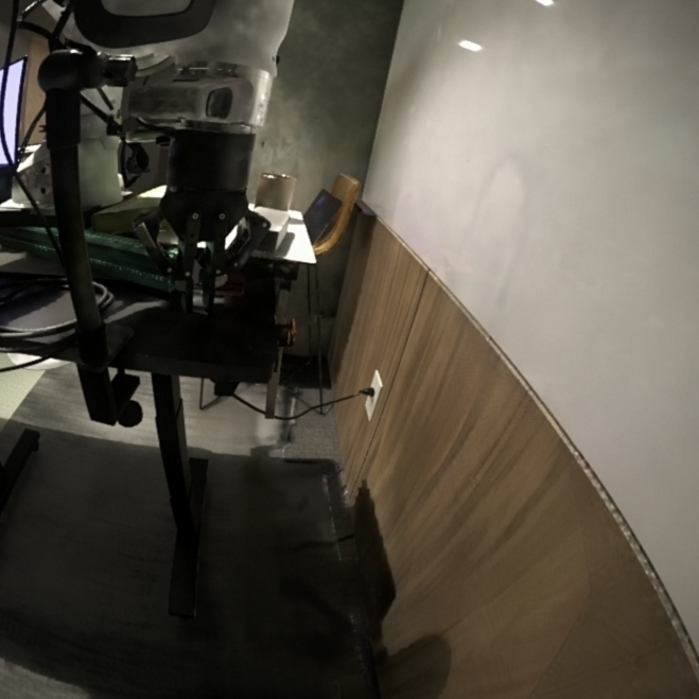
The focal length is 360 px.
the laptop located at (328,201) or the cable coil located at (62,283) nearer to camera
The cable coil is nearer.

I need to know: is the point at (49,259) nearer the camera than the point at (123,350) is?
no

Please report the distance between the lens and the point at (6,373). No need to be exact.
I'd say 4 ft.

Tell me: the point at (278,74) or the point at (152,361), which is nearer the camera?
The point at (152,361), I think.

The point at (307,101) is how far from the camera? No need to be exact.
Close to 4 ft.

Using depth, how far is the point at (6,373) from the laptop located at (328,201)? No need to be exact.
Approximately 6 ft.

